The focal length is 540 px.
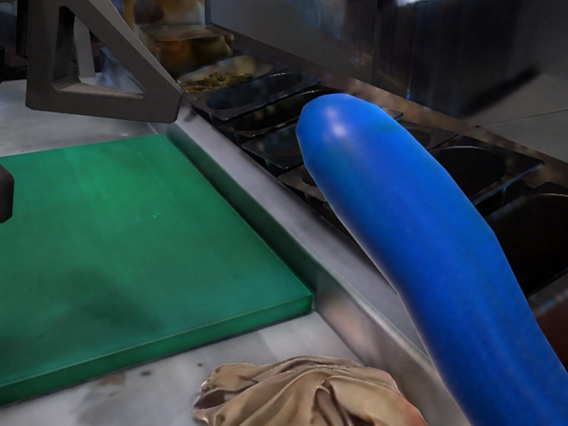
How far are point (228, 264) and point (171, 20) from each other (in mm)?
726

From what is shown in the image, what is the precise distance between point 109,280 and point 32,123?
55.4 centimetres

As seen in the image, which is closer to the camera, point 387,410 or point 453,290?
point 453,290

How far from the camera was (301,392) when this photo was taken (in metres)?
0.318

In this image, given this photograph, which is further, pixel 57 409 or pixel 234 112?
pixel 234 112

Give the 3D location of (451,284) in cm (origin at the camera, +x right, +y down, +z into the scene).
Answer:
(3.6, 1.5, 11.8)

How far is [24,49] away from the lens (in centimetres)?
23.0

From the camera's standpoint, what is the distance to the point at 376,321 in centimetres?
38.2

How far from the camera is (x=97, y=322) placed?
0.420 metres

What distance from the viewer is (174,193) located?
0.631 metres

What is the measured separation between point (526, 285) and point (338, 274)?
6.69 inches

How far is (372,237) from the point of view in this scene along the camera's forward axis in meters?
0.119

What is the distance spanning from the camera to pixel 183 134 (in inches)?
28.80

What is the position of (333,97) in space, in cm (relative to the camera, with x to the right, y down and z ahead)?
(1.1, -2.6, 12.4)

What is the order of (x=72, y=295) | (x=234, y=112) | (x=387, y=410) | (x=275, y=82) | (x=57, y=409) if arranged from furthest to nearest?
(x=275, y=82) > (x=234, y=112) > (x=72, y=295) > (x=57, y=409) > (x=387, y=410)

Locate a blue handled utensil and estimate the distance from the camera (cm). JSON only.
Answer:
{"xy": [364, 154], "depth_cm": 11.6}

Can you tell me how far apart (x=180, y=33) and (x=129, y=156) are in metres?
0.371

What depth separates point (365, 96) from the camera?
731 millimetres
